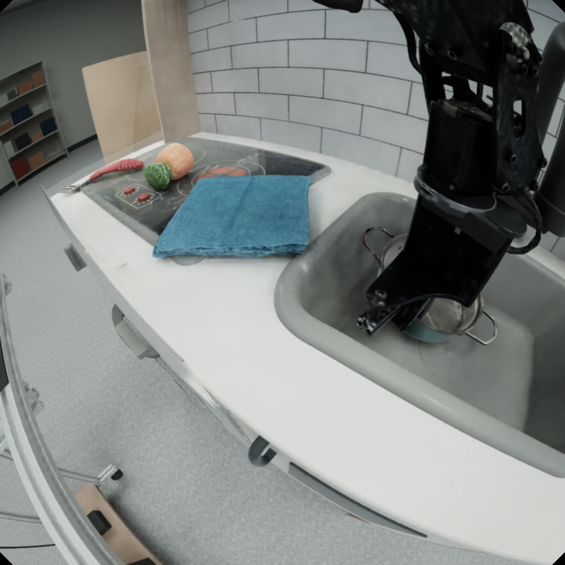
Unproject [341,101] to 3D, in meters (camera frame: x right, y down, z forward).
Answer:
(0.066, -0.200, 0.247)

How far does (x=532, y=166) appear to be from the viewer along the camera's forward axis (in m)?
0.07

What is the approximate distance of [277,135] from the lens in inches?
12.96

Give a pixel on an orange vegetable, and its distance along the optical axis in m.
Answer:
(174,165), 0.232 m

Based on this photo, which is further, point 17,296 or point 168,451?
point 17,296

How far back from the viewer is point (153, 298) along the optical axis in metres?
0.15

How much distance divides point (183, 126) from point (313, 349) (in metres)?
0.43

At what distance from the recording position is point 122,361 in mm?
833

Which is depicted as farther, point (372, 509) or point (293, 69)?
point (293, 69)

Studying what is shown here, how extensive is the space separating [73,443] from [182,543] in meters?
0.49

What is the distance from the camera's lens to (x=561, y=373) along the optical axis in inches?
4.72

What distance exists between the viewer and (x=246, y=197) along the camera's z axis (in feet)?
0.68

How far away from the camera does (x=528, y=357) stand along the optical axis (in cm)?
17.1

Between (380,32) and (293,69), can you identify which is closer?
(380,32)

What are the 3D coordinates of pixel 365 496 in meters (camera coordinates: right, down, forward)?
(0.033, 0.084, 0.079)

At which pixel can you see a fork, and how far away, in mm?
[99, 173], 275 mm

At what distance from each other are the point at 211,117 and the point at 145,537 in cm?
101.5

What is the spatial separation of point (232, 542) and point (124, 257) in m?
0.75

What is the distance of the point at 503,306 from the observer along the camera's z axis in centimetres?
20.0

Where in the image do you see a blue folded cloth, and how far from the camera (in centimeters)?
(263, 231), 17.4 centimeters
